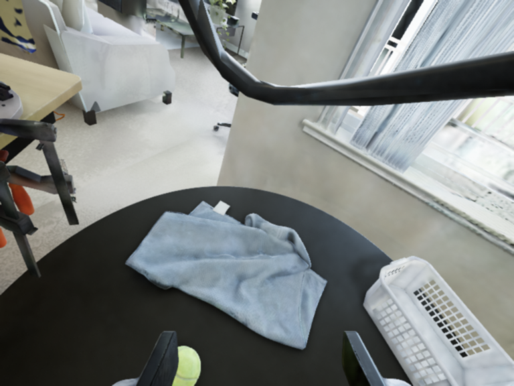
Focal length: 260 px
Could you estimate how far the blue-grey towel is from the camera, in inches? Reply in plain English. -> The blue-grey towel sits about 23.3in away.
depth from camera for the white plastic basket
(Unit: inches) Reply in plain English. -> Close to 28.6in.
